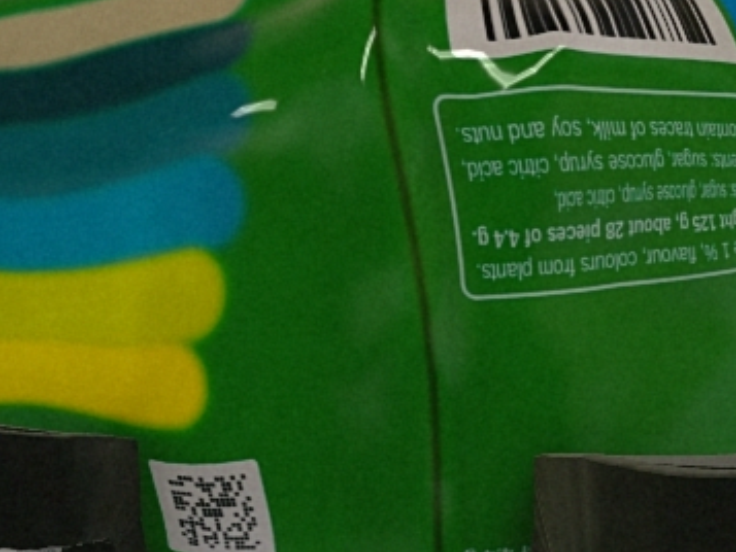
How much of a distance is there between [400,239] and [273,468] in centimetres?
2.8

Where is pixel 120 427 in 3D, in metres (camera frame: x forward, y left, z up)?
(0.068, 0.027, -0.017)

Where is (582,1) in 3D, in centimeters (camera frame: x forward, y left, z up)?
(6.5, -2.4, 3.0)

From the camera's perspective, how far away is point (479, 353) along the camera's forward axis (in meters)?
0.065

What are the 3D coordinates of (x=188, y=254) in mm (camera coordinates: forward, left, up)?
(67, 19, 2)

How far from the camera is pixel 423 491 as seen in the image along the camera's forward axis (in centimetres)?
6.4

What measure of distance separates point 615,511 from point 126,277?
0.053 meters

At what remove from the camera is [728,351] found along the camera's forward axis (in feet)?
0.215

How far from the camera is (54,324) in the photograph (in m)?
0.068

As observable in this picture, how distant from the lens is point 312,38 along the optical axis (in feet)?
0.205

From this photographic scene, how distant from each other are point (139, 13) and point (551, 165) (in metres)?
0.053

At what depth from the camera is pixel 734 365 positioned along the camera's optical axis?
0.066 metres

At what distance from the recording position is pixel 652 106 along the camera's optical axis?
0.062 meters

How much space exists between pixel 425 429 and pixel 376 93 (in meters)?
0.033

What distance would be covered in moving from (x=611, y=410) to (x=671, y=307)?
0.013 m

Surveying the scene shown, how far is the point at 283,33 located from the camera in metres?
0.065

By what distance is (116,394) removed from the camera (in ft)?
0.222

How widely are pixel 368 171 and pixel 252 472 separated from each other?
34 millimetres
